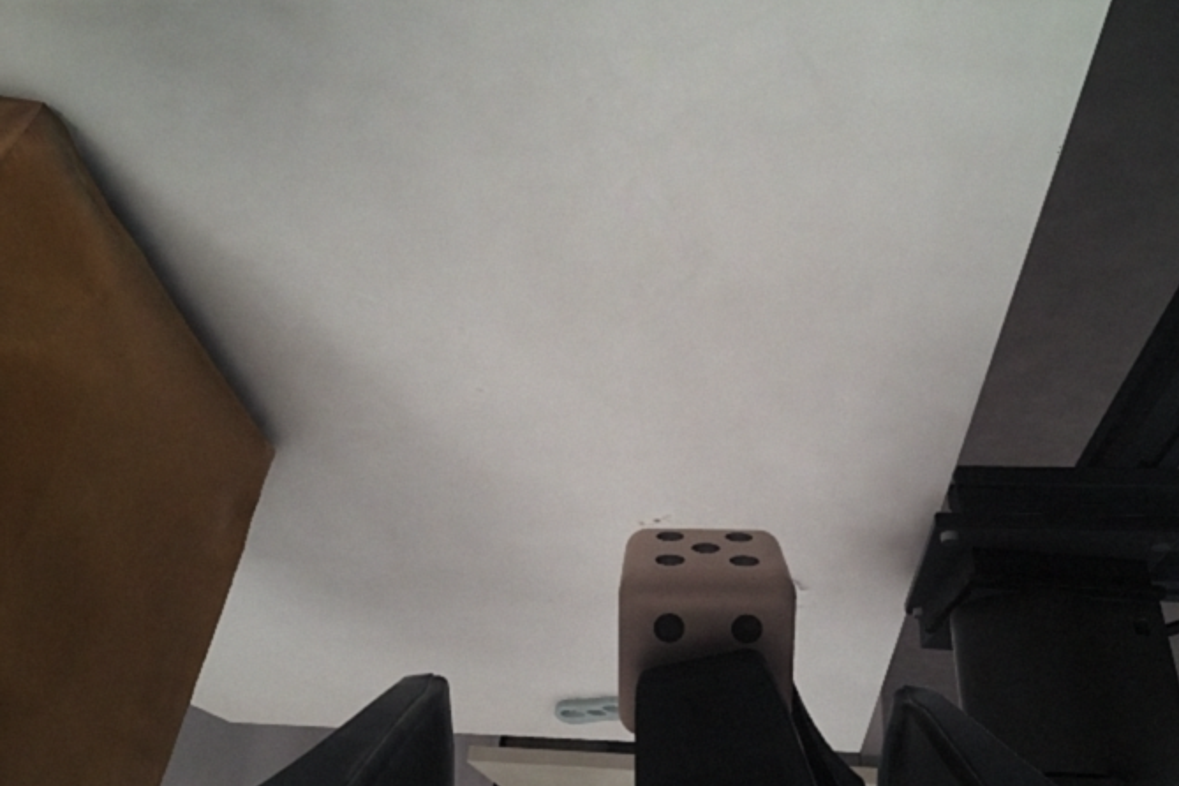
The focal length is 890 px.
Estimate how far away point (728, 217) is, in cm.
28.0
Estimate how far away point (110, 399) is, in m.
0.29
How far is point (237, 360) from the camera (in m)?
0.37
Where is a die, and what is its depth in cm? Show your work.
Position in the image: (675, 571)
Edges: (619, 630), (794, 630)
Span in the image = 794 - 619 = 175 px
True span ≈ 2.9 cm
Depth = focal length · true span / span in the image = 890 · 2.9 / 175 = 14.7 cm
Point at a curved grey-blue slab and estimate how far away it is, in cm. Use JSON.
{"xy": [608, 712], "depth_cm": 81.7}
